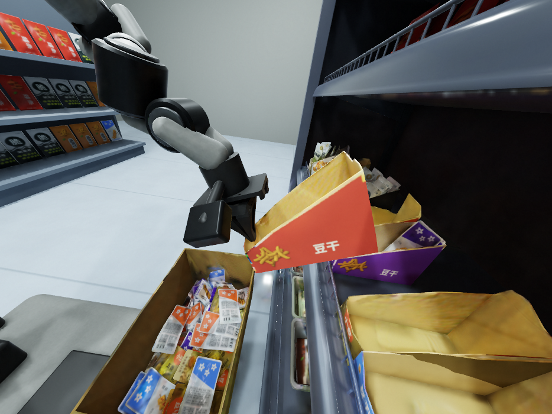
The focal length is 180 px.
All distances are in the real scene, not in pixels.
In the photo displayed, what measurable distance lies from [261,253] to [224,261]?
0.388 metres

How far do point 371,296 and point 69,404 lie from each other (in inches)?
27.09

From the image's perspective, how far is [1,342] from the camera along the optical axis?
40.2 centimetres

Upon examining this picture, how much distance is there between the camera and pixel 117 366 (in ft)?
1.169

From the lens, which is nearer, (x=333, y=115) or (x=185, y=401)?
(x=185, y=401)

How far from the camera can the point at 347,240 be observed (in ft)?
0.759

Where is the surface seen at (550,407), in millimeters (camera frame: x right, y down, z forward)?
(284, 208, 191)

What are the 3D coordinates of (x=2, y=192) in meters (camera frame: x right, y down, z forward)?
(-1.826, -0.096, 1.148)

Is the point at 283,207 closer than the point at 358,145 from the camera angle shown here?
Yes

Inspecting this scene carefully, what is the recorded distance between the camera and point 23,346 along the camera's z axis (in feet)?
1.517

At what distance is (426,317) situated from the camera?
0.291 metres

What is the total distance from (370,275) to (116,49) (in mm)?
500

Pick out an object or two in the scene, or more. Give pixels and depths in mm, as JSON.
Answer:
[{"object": "brown cardboard box", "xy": [198, 265], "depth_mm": 615}, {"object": "red display box", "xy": [330, 214], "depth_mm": 213}, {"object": "blue packet", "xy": [156, 388], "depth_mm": 395}]

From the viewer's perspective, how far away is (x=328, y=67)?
780 millimetres

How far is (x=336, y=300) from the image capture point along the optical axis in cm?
29.9

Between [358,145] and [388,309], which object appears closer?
[388,309]

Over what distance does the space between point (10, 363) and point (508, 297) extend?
984 millimetres

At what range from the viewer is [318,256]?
0.253m
